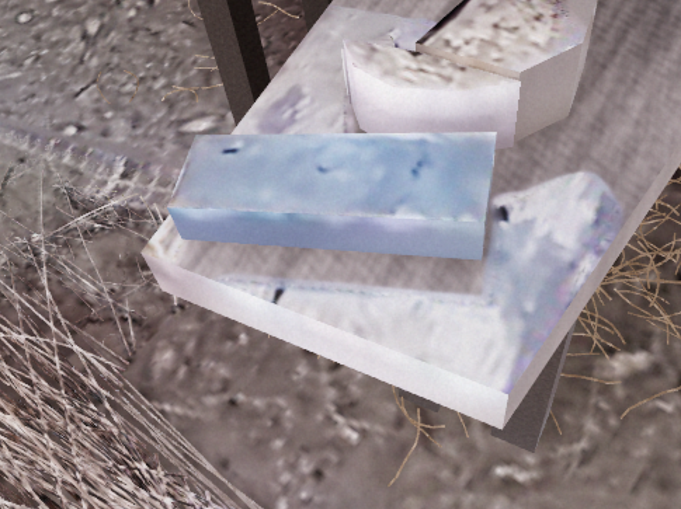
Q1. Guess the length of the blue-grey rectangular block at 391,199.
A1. About 13.3 centimetres

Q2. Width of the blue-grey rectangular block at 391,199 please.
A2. About 5.1 centimetres

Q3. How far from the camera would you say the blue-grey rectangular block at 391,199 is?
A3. About 28.8 centimetres

